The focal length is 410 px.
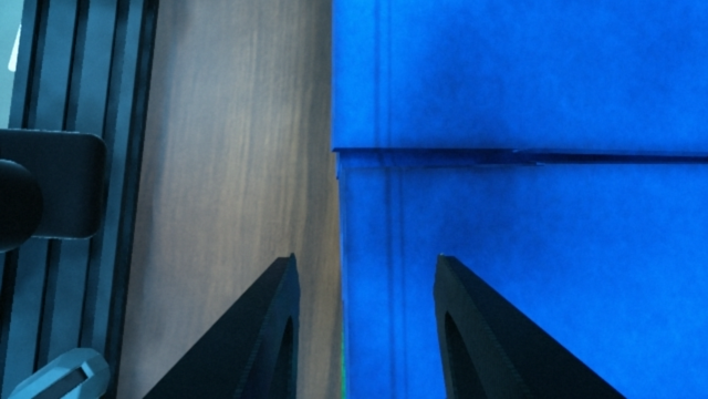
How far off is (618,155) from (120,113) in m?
0.217

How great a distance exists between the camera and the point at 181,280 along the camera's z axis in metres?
0.213

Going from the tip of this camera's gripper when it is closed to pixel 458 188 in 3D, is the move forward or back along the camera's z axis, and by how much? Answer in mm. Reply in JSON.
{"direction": "forward", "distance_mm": 29}

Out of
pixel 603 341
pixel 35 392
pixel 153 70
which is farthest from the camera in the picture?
pixel 153 70

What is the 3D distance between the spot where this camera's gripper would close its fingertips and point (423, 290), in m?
0.036

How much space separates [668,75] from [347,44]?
106 millimetres

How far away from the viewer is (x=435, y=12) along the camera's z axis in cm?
13.6

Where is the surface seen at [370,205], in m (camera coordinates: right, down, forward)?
(0.005, 0.002, 0.132)

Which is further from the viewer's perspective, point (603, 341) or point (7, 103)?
point (7, 103)

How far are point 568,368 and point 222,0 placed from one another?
23.4 centimetres

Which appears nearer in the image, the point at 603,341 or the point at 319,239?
the point at 603,341

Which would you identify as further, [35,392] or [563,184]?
[35,392]

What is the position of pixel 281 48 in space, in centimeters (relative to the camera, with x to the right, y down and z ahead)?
(-3.9, -8.2, 22.0)

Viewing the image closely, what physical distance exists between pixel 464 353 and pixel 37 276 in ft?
0.684

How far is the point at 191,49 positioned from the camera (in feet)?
0.721

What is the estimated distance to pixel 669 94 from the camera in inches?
5.24

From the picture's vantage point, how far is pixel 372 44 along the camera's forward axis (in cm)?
13.5

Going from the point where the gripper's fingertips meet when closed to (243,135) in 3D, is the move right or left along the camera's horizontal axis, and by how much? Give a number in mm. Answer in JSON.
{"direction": "left", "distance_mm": 61}

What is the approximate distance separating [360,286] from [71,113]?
0.591ft

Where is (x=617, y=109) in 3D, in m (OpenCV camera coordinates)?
(0.086, -0.029, 0.133)

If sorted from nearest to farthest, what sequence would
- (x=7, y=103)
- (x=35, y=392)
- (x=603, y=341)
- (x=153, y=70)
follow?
(x=603, y=341) < (x=35, y=392) < (x=153, y=70) < (x=7, y=103)

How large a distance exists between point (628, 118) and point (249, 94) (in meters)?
0.172

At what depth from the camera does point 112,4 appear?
8.06 inches

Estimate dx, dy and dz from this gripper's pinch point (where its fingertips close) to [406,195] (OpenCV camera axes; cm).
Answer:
(1.5, -2.0, 2.9)

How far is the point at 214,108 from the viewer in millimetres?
218

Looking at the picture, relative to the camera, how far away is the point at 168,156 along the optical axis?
217mm

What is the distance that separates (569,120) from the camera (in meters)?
0.132
